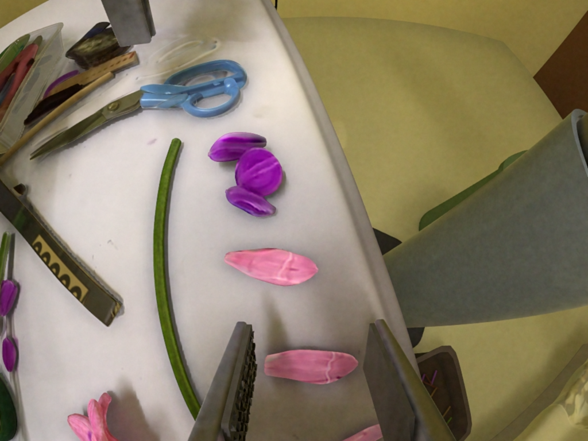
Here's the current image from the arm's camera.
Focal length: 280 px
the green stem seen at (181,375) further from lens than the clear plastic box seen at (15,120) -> no
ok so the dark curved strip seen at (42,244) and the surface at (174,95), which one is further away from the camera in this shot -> the surface at (174,95)
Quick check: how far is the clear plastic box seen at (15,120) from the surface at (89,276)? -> approx. 18.7 cm
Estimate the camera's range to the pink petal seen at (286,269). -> approx. 16.3 cm
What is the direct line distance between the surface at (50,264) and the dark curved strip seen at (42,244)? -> approx. 1.8 cm
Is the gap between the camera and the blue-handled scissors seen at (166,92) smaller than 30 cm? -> yes
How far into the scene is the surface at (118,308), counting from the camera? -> approx. 14.3 cm
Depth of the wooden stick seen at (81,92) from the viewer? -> approx. 19.4 cm
